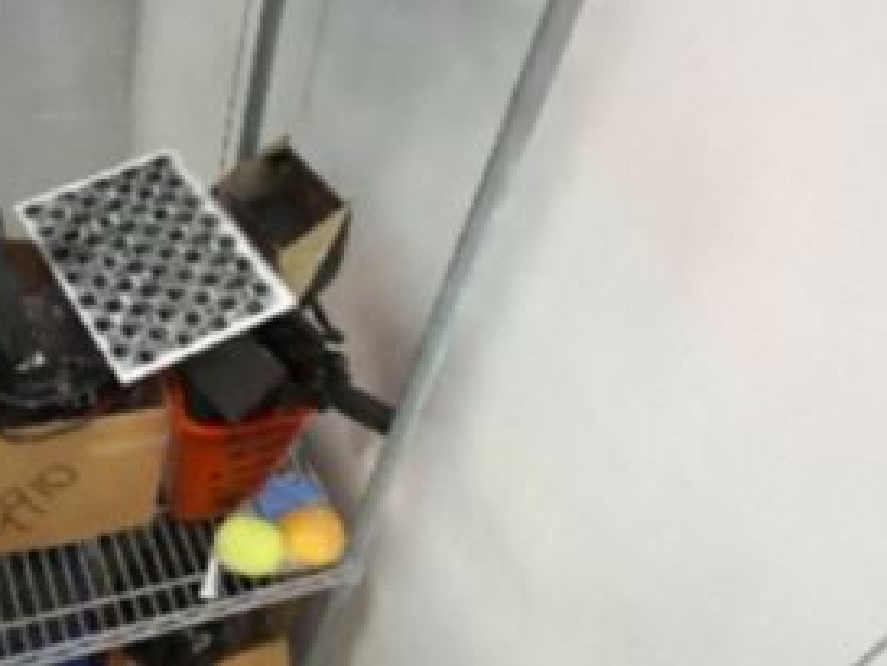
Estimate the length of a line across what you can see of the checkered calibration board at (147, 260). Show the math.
Real span ~ 20.1 cm
Endpoints: (74, 306), (226, 212)
Apparent span = sqrt((226 - 74)**2 + (306 - 212)**2) = 179 px
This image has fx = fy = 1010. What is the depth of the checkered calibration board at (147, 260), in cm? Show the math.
Depth = focal length * real span / apparent span = 1010 * 20.1 / 179 = 113.4 cm
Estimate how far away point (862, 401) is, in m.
0.691
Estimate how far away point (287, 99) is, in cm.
137.7
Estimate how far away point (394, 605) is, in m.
1.355
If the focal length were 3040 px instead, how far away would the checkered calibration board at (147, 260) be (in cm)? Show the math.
Depth = focal length * real span / apparent span = 3040 * 20.1 / 179 = 341.4 cm
